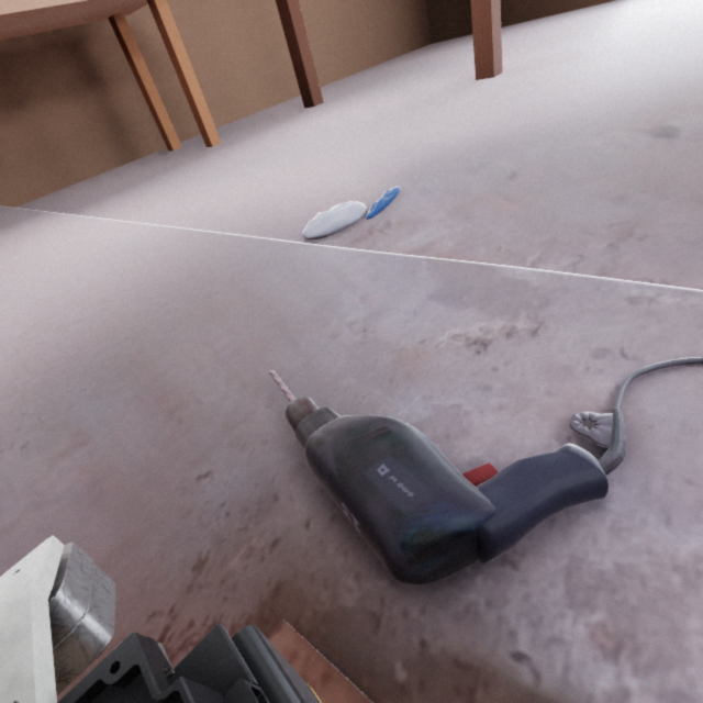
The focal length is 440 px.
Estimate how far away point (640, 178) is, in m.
0.854
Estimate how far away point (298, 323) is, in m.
0.642
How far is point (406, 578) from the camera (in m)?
0.289
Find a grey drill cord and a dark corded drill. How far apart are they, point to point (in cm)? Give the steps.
Grey drill cord: pixel (615, 432), depth ≈ 35.0 cm
Dark corded drill: pixel (367, 475), depth ≈ 32.1 cm
Difference in the image plane ≈ 20.1 cm
Depth difference = 35.0 − 32.1 = 2.9 cm
Distance = √(difference in the image plane² + depth difference²) = √(20.1² + 2.9²) = 20.3 cm
